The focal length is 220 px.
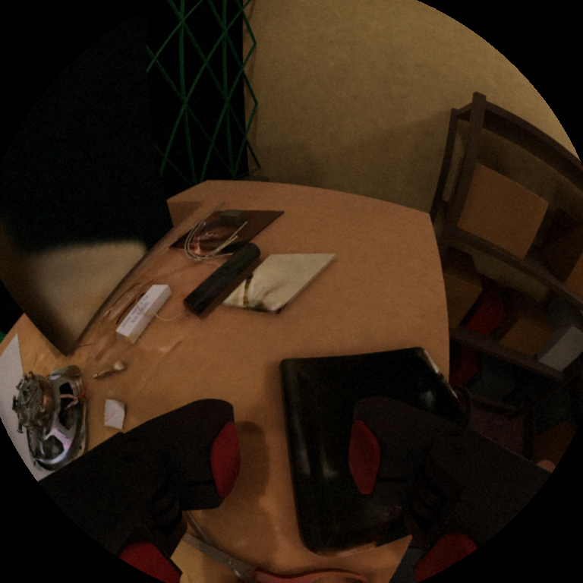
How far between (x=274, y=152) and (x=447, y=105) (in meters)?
0.860

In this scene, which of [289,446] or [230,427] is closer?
[230,427]

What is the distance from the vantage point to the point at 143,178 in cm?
24.5

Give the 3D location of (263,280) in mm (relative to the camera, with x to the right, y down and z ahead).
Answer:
(-31, -12, 237)

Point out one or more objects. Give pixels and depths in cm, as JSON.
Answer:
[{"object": "cream angular plate", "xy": [299, 271], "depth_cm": 24.9}, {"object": "white cement resistor", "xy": [155, 294], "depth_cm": 21.1}, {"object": "white paper scrap", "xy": [111, 414], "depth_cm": 12.0}, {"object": "scissors", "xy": [188, 516], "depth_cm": 7.6}]

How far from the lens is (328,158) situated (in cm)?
88.1

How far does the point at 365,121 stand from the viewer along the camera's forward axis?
687 millimetres

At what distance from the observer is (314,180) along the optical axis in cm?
98.9

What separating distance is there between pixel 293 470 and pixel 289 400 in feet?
0.161

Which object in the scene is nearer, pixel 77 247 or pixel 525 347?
pixel 77 247

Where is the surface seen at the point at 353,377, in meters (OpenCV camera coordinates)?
(0.049, 0.068, 0.159)

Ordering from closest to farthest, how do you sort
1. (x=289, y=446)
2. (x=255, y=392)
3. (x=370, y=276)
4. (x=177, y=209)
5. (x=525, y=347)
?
(x=289, y=446) < (x=255, y=392) < (x=370, y=276) < (x=177, y=209) < (x=525, y=347)

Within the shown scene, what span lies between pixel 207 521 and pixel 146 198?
38.9cm

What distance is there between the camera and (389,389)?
5.85 inches

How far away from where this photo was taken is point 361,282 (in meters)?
0.245

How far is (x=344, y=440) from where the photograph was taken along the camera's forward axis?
12.3cm

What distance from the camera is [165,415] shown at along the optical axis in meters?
0.080

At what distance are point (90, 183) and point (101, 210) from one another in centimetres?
4.0
